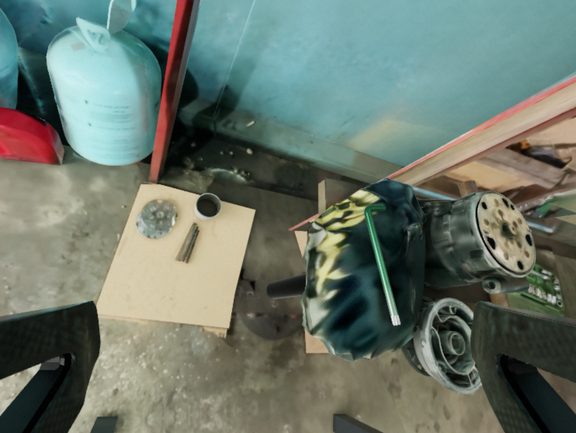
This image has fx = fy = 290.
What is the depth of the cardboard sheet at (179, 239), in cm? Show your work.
Actual size ≈ 36.6 cm
Edges: (161, 320), (190, 192)
Size in pixels = √((190 - 161)² + (320 - 192)²) = 131 px
Distance = focal length · actual size / size in pixels = 290 · 36.6 / 131 = 81.0 cm
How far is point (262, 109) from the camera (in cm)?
99.6
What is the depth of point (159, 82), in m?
0.71
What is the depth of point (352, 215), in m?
0.39
